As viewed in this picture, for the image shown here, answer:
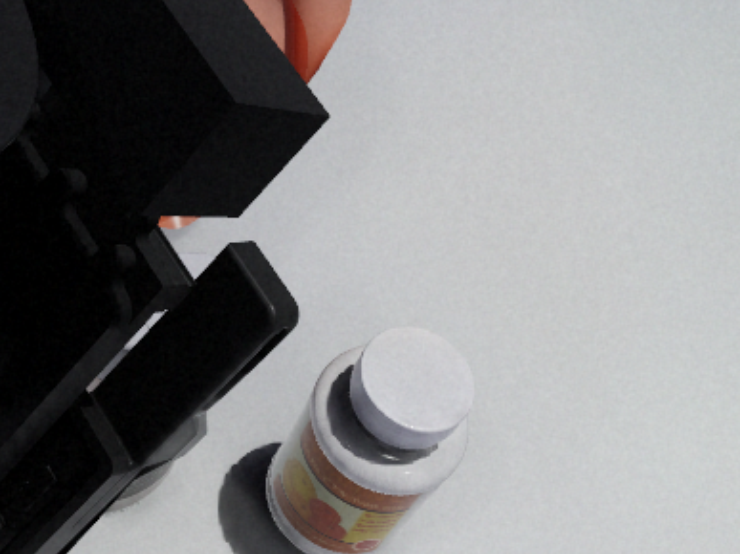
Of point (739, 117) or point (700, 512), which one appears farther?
point (739, 117)

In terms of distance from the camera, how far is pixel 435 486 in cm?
40.2

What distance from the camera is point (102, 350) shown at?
0.790 feet

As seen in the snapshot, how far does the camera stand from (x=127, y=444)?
0.866 ft

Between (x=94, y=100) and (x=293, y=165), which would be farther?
(x=293, y=165)

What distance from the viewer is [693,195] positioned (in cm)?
62.5

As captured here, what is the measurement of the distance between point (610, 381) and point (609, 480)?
0.164 ft

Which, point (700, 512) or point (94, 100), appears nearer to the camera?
point (94, 100)

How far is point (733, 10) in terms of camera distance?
2.392ft

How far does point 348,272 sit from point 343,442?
0.145 m

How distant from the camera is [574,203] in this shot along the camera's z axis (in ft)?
1.953

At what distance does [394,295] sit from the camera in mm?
529

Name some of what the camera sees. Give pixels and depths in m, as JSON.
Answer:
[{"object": "bottle", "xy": [358, 518], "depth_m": 0.414}]

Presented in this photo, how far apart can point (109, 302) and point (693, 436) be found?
0.364 metres

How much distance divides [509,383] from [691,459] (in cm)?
8.7

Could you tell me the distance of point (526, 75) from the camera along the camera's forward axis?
63.7cm

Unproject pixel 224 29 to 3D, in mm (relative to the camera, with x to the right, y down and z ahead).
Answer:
(-23, -39, 192)

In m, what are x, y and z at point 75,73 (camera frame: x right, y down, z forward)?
(-0.047, -0.032, 0.193)
